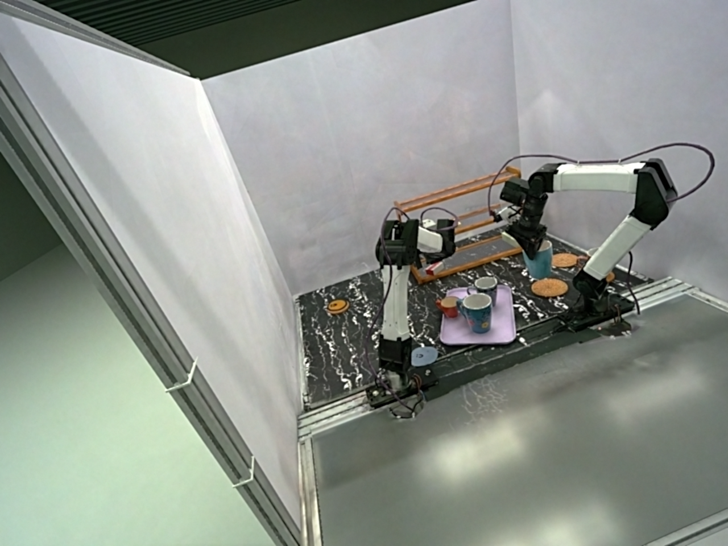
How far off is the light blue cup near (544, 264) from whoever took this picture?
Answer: Roughly 1116 millimetres
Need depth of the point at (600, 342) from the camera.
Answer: Roughly 975 millimetres
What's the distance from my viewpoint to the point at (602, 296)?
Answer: Roughly 1010 millimetres
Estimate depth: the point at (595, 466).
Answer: Roughly 710 millimetres
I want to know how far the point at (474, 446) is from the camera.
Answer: Roughly 812 millimetres
